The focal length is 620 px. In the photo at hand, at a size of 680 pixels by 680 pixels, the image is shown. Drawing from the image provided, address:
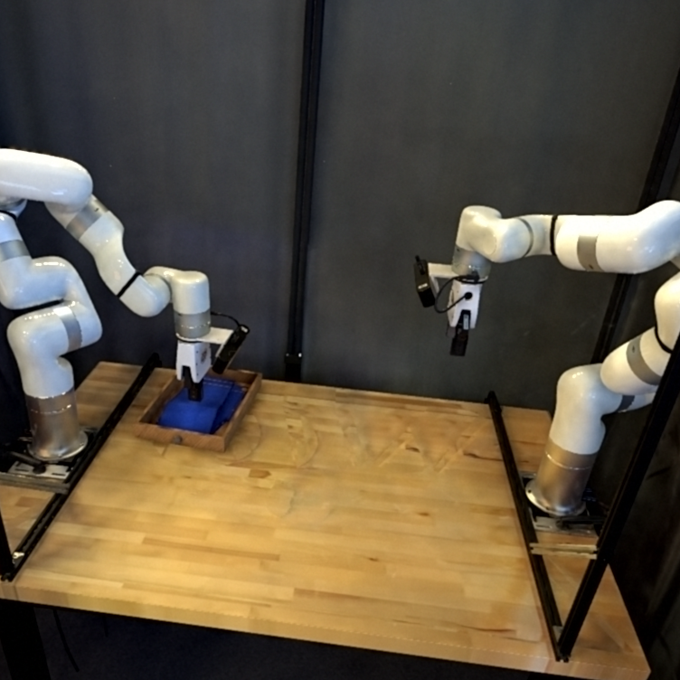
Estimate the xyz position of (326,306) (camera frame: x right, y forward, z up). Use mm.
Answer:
(-40, 1816, 96)

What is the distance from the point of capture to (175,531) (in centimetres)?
117.2

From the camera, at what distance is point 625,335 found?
1749 mm

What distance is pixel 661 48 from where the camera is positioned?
1466 mm

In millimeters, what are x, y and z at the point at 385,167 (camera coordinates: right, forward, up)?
(115, 1633, 440)

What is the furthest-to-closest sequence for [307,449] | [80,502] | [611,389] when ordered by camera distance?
[307,449] > [80,502] > [611,389]

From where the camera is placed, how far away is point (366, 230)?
1.709 m

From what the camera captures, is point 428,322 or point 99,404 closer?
point 99,404

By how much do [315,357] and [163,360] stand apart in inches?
18.50

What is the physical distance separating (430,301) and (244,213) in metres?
0.683

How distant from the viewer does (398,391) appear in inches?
75.79

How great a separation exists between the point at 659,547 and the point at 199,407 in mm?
1176

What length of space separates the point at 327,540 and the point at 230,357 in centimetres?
43.1

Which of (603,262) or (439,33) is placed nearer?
(603,262)

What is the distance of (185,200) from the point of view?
168.6cm

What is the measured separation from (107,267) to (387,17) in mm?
859

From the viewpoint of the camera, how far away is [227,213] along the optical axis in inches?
67.01

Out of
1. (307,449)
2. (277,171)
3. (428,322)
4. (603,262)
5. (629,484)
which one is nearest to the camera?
(629,484)

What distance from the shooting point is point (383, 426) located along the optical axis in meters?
1.547

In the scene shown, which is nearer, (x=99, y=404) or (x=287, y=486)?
(x=287, y=486)

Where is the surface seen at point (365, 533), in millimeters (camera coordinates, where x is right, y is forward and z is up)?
(50, 1213, -380)

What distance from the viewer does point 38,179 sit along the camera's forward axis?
3.806 feet

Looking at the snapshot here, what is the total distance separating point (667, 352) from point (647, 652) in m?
0.984
